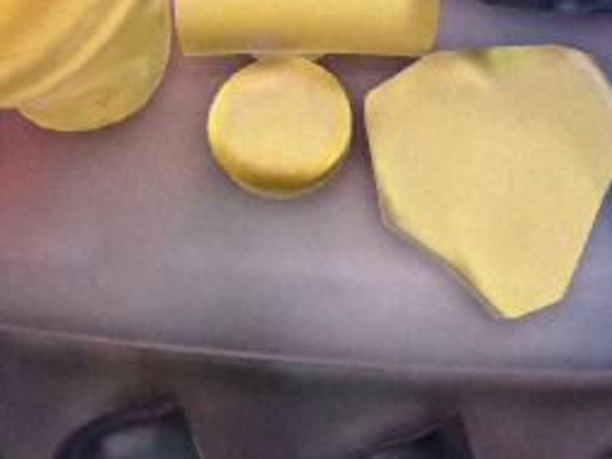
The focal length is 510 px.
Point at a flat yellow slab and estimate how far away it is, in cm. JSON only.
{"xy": [489, 180], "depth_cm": 18.1}
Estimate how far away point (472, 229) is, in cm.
18.0
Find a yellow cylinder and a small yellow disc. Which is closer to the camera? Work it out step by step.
Yellow cylinder: at (231, 15), depth ≈ 15.6 cm
Small yellow disc: at (268, 117), depth ≈ 18.8 cm
Compare the depths: 15.6 < 18.8
Closer to the camera: yellow cylinder
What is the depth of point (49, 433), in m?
0.172
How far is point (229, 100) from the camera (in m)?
0.189
